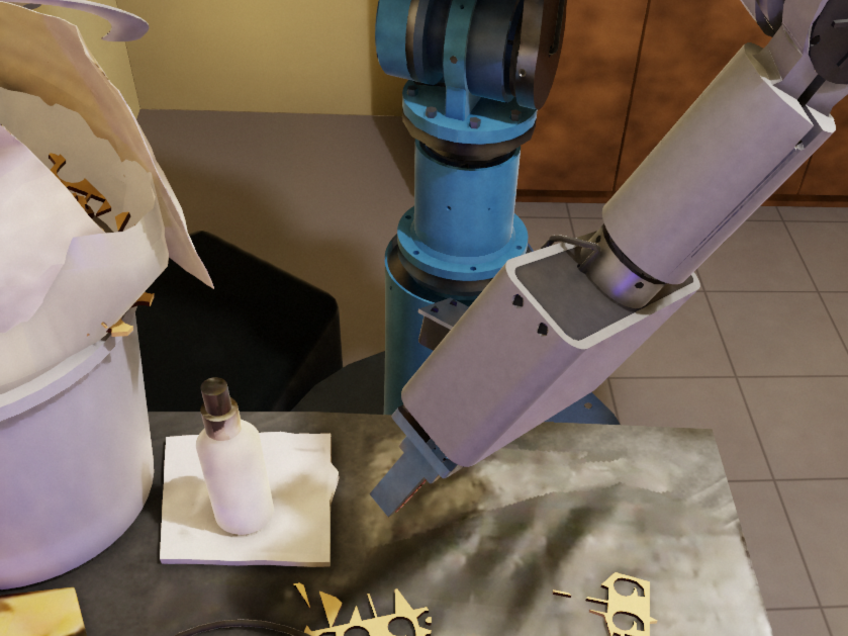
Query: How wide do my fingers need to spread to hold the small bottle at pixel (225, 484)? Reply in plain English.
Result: The small bottle at pixel (225, 484) is approximately 0.04 metres in width.
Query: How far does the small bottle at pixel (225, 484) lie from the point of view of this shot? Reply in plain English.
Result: The small bottle at pixel (225, 484) sits 0.55 metres from the camera.
